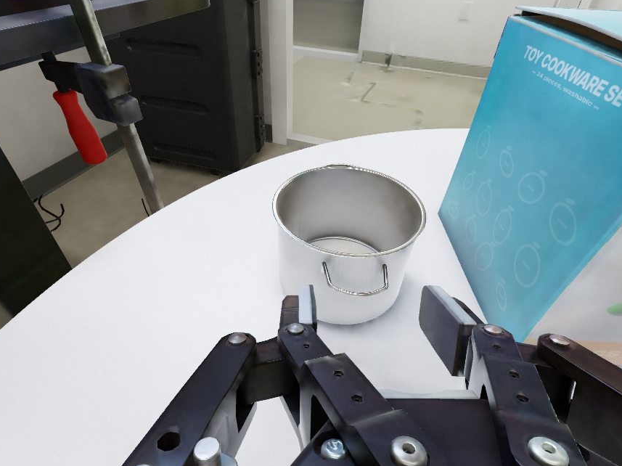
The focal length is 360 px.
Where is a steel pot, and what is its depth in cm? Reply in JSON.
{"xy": [328, 209], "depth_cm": 28.4}
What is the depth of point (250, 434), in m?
0.185
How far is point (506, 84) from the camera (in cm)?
22.9
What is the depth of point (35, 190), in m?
1.533
